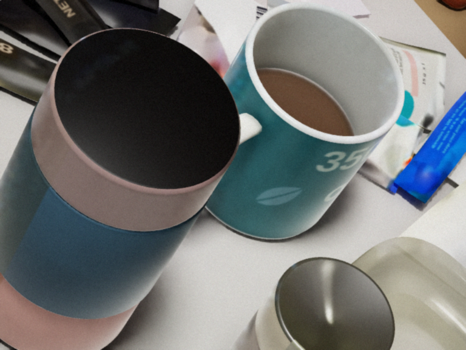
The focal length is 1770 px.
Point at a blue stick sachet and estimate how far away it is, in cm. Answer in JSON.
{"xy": [438, 153], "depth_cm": 93.5}
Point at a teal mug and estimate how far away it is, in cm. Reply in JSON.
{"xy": [306, 85], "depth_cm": 88.5}
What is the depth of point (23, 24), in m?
0.891
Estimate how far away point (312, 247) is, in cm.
88.8
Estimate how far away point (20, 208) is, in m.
0.730
